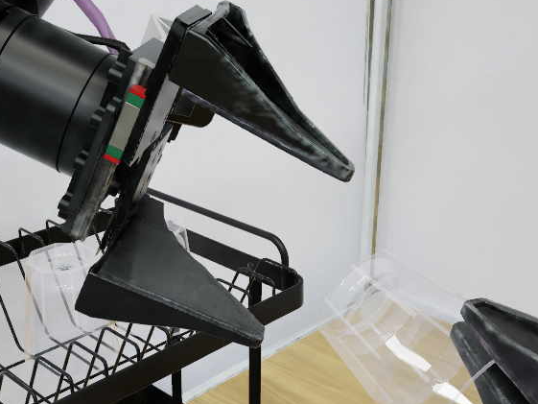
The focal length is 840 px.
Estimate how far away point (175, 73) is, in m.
0.314
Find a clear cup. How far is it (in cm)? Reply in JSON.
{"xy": [434, 383], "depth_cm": 30.5}
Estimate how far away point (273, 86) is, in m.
0.356
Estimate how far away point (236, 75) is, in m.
0.311
